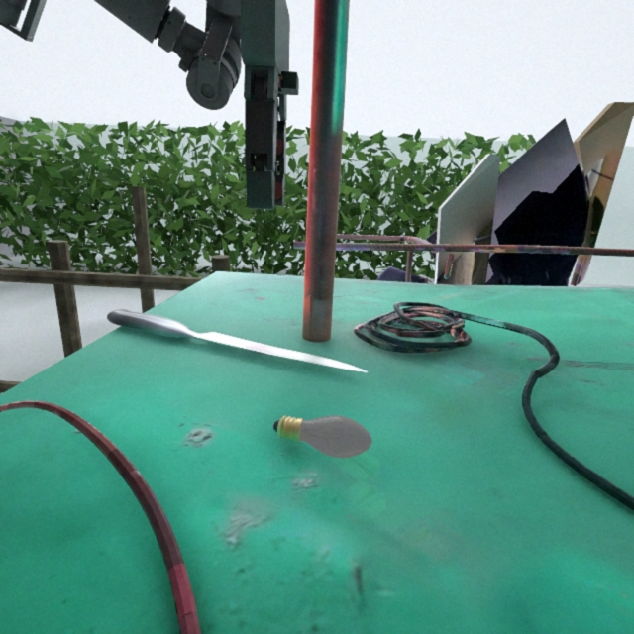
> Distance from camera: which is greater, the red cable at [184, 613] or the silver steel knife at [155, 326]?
the silver steel knife
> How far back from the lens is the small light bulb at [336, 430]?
around 18.5 cm
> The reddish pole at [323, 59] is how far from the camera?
around 29.2 cm
